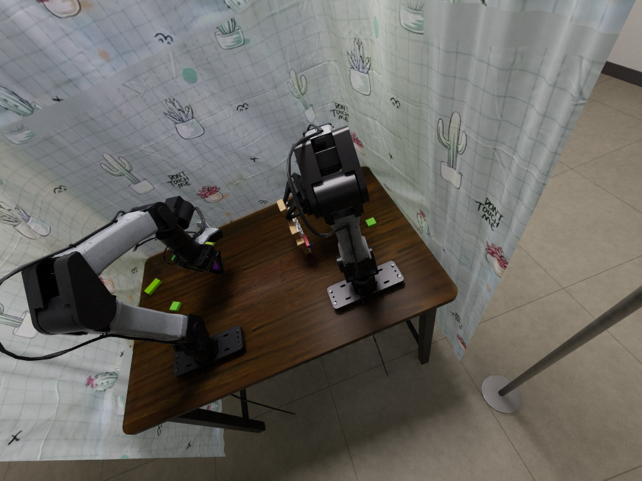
Prompt: In this picture, how far from the camera is pixel (405, 336)?
Response: 1.38 meters

Prompt: Pick the farther one: pixel (518, 295) or pixel (308, 271).
Response: pixel (518, 295)

Prompt: How far away from the viewer does pixel (356, 446) sit?
Response: 1.17 meters

